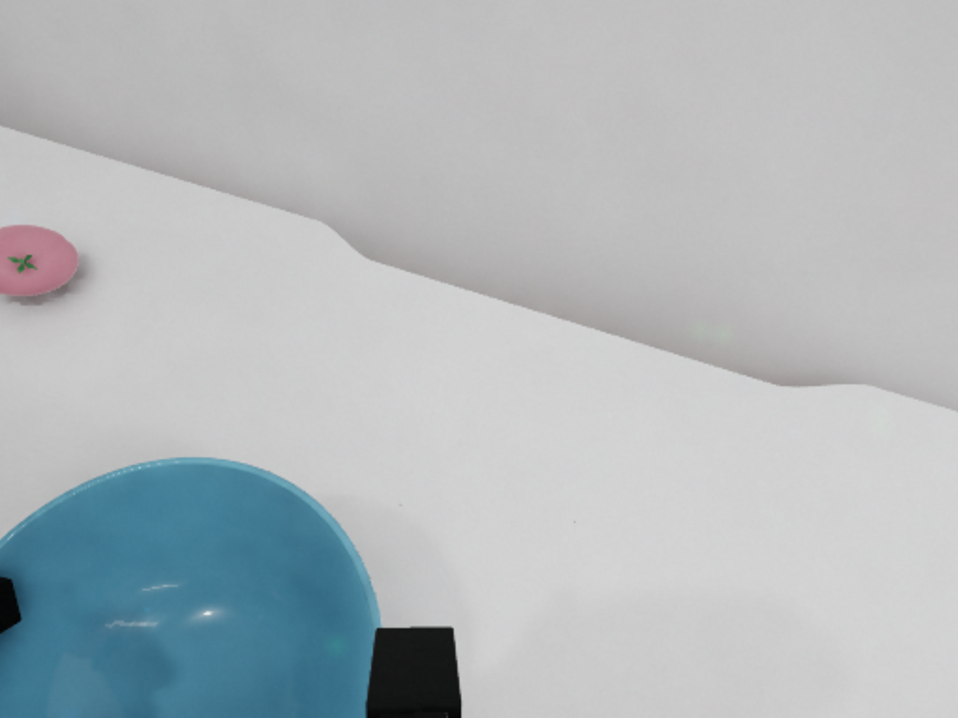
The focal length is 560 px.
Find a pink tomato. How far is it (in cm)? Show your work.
Location: (12, 255)
Endpoints: (19, 224), (19, 295)
Size in the image = 295 - 224 = 71 px
True size ≈ 5.1 cm
Distance = focal length · true size / size in the image = 560 · 5.1 / 71 = 40.2 cm
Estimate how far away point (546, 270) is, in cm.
43.2
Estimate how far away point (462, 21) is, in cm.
31.6
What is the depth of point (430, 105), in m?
0.363
